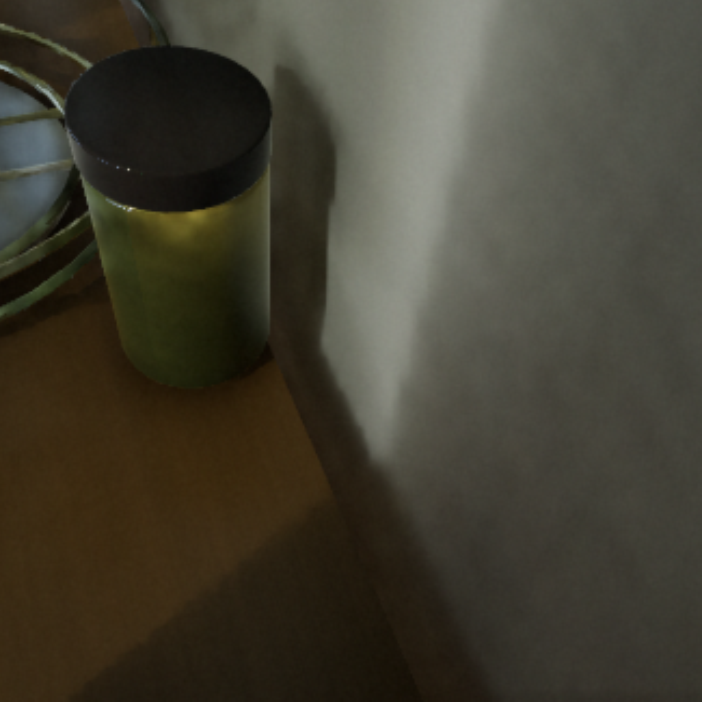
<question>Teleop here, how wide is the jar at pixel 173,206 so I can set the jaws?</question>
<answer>Roughly 0.041 m.</answer>
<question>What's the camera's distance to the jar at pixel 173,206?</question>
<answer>Roughly 0.180 m.</answer>
